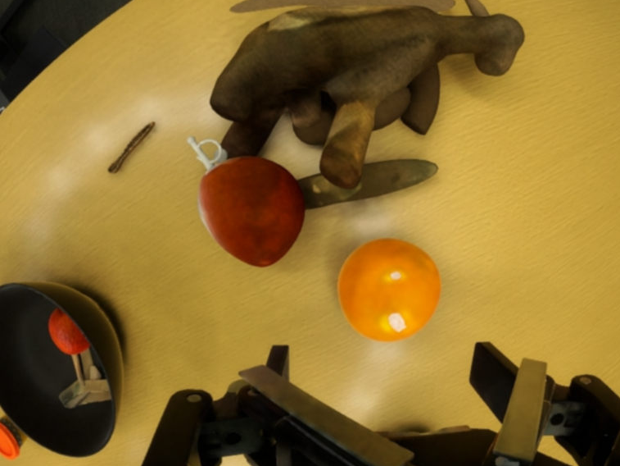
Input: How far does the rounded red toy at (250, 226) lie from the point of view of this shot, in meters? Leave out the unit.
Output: 0.21
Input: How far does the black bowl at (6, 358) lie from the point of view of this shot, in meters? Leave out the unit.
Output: 0.26
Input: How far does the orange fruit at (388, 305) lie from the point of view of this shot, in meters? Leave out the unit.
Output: 0.23
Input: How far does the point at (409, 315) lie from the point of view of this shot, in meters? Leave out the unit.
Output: 0.23
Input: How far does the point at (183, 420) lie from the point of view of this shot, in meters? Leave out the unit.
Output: 0.09
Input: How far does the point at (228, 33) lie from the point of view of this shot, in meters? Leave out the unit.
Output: 0.27
